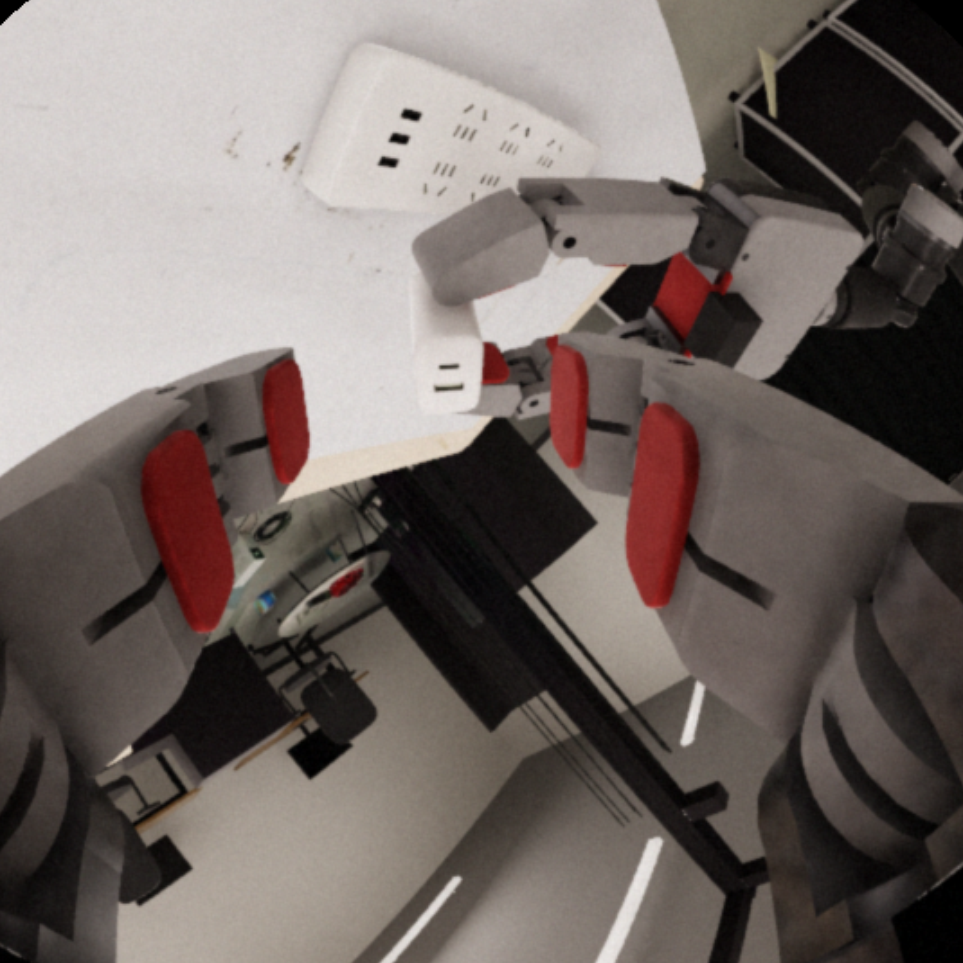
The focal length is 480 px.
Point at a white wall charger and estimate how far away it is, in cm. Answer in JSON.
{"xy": [449, 355], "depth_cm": 18.1}
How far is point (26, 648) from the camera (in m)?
0.037
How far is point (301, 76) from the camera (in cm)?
13.3
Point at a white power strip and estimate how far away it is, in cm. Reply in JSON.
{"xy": [387, 103], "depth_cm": 15.0}
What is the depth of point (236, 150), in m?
0.149
